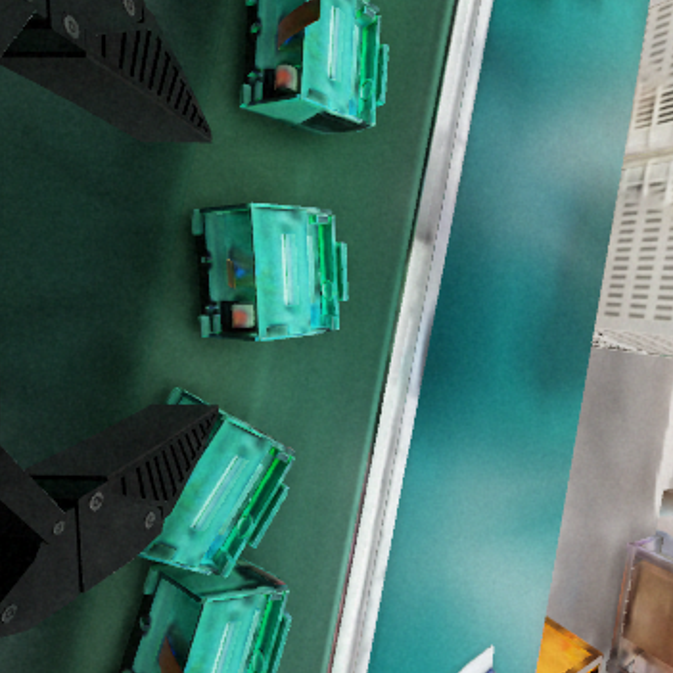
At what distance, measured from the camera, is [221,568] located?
247 millimetres

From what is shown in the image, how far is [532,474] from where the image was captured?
0.479 metres

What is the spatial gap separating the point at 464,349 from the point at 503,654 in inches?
14.39

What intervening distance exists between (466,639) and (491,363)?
0.930 ft

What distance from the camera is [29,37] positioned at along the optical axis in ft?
0.348

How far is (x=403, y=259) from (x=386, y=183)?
0.061 m

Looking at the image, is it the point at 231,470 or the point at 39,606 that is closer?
the point at 39,606

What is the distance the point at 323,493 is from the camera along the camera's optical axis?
1.092 feet

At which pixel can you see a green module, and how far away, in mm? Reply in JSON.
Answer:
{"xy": [246, 246], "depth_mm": 243}

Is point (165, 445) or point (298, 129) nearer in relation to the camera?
point (165, 445)

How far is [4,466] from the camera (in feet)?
0.311

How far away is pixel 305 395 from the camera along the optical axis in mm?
315

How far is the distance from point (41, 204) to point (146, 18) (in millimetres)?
129

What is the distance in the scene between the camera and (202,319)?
25.9cm

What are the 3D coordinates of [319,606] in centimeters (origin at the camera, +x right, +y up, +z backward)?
(-0.9, -20.3, -34.3)

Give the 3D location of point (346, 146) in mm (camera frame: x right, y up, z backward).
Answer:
(9, 136, -309)

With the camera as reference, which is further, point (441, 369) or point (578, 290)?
point (578, 290)

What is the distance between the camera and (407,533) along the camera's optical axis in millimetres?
378
